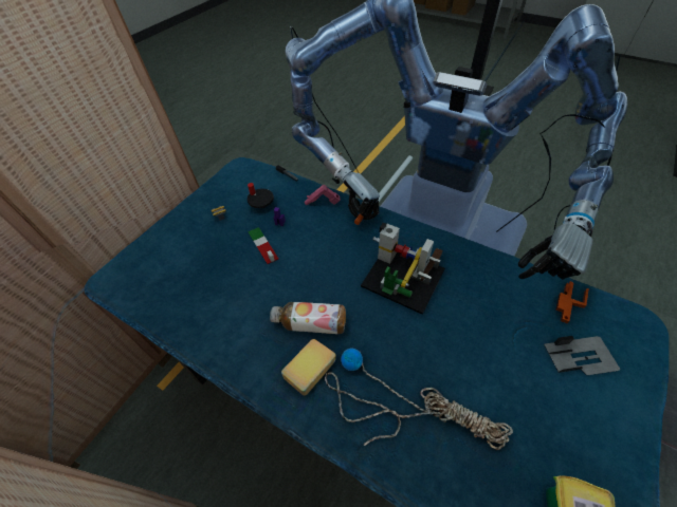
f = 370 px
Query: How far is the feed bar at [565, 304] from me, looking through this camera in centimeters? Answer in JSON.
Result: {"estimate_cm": 93.9}
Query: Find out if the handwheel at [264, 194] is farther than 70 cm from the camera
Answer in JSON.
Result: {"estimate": true}
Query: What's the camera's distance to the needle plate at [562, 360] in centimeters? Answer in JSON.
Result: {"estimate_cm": 85.8}
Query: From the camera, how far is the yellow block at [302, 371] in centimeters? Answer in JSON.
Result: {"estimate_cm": 83.1}
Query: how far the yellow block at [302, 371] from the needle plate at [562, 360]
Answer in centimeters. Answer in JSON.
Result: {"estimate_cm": 59.4}
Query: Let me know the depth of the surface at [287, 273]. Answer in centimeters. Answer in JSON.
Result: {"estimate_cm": 104.5}
